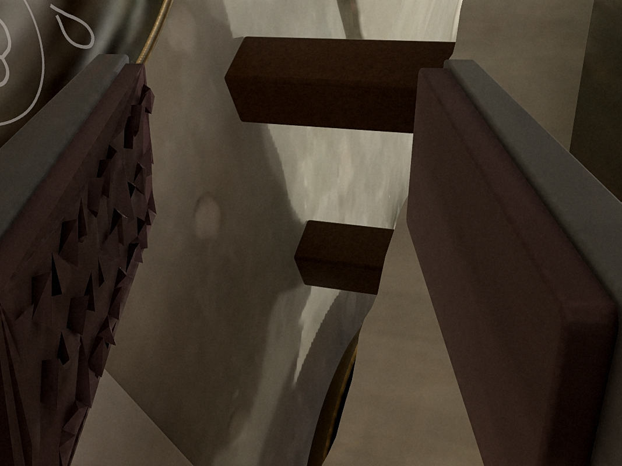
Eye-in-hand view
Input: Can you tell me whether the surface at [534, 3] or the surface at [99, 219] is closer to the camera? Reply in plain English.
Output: The surface at [99, 219].
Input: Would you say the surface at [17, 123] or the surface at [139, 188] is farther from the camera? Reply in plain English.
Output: The surface at [17, 123] lies farther out.
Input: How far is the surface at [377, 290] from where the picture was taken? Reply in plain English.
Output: It's 656 millimetres away.
